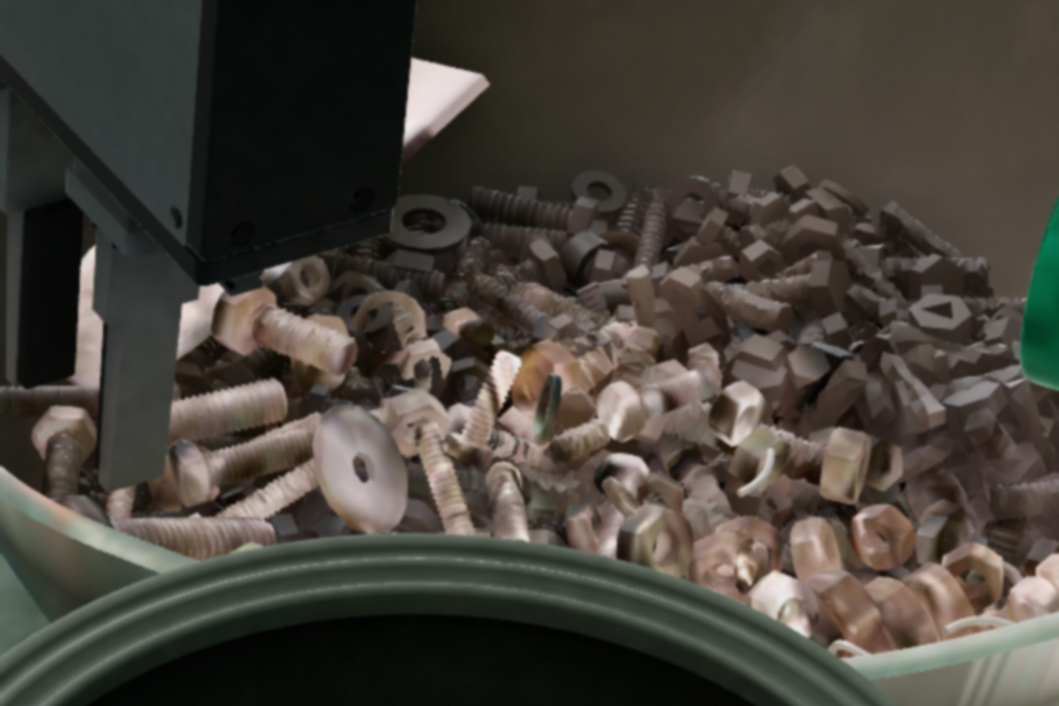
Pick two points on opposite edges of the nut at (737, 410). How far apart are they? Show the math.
True span ≈ 1.4 cm
Edges: (714, 434), (758, 390)
Span in pixels = √((758 - 714)² + (434 - 390)²) = 62 px
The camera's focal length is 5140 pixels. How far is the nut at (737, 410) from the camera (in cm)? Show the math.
Distance from the camera = focal length · true span / span in pixels = 5140 · 1.4 / 62 = 116.1 cm
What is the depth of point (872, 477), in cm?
117.4
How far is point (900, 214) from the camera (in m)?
1.250
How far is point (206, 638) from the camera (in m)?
0.868
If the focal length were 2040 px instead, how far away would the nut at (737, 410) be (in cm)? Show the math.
Distance from the camera = focal length · true span / span in pixels = 2040 · 1.4 / 62 = 46.1 cm
